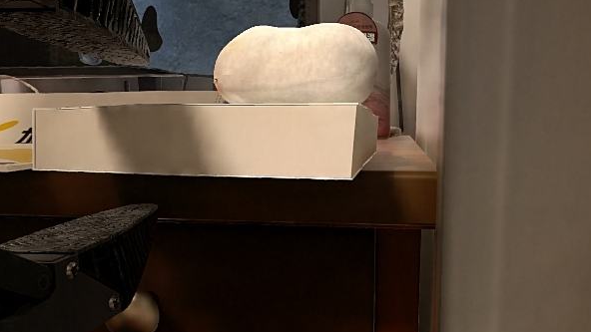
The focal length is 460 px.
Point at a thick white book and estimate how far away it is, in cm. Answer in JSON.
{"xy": [303, 138], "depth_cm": 15.7}
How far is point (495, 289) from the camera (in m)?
0.17
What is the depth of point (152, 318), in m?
0.22
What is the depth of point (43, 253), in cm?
12.7
